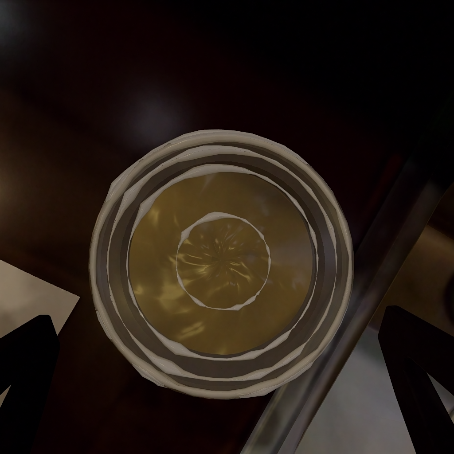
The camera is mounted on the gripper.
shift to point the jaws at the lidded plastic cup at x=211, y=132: Left by 0.002 meters, then up by 0.049 meters
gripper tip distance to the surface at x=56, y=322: 0.125 meters
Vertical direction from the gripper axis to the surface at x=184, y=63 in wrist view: Up
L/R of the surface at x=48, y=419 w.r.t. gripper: Left
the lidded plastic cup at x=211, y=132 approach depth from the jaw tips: 0.038 meters
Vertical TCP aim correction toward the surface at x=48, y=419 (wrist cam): Down
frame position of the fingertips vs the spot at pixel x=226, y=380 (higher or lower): Higher
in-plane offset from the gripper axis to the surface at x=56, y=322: Left by 0.089 meters, then down by 0.061 meters
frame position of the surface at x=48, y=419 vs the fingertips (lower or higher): Lower
